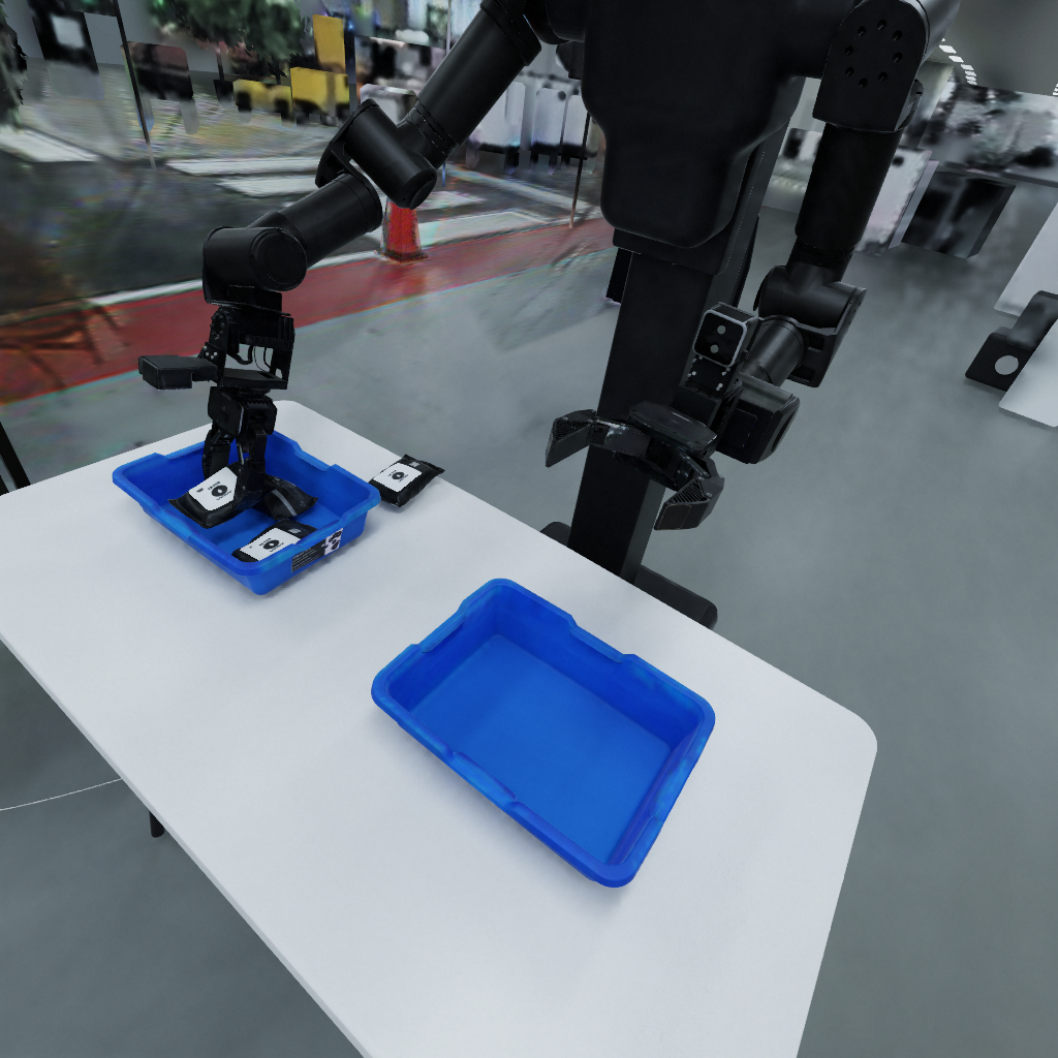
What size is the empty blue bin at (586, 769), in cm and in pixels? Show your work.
Actual span: about 31.9 cm
Edges: (439, 625), (671, 808)
Span in pixels = sqrt((671 - 439)^2 + (808 - 625)^2) = 295 px
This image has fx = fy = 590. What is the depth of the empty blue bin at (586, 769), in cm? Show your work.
Distance from the camera = focal length * actual span / span in pixels = 590 * 31.9 / 295 = 63.8 cm
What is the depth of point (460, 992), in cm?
49.4
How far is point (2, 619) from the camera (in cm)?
72.1
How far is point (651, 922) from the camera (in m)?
0.553
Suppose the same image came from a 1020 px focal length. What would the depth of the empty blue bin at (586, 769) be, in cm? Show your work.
Distance from the camera = focal length * actual span / span in pixels = 1020 * 31.9 / 295 = 110.3 cm
